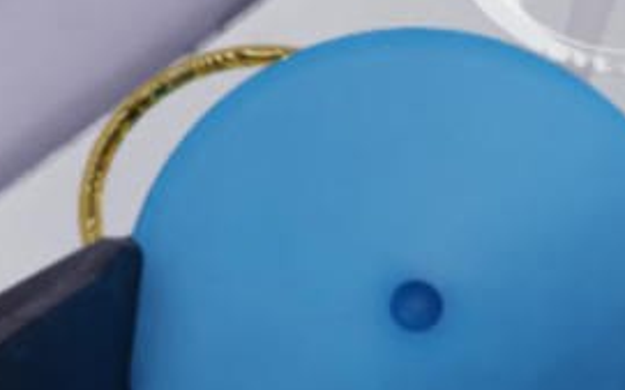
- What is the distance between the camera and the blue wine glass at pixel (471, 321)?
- Roughly 14 cm
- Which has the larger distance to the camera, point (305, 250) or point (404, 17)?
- Point (404, 17)
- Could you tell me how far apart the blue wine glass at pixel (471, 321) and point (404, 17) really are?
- Roughly 46 cm
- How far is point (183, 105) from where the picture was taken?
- Roughly 58 cm
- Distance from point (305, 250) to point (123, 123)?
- Roughly 7 cm
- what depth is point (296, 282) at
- Roughly 15 cm
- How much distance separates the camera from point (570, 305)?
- Roughly 14 cm
